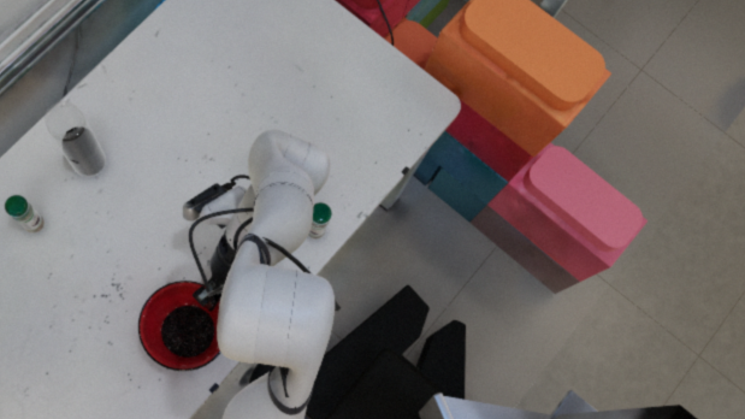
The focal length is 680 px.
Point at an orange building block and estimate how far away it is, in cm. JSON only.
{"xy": [530, 96], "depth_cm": 131.0}
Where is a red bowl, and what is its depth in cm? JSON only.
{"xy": [166, 296], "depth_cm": 119.8}
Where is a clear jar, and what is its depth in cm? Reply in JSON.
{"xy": [58, 113], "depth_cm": 115.6}
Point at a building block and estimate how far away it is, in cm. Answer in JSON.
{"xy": [482, 136], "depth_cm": 152.1}
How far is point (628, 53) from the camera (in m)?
2.02
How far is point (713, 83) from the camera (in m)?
2.01
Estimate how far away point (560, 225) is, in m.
1.57
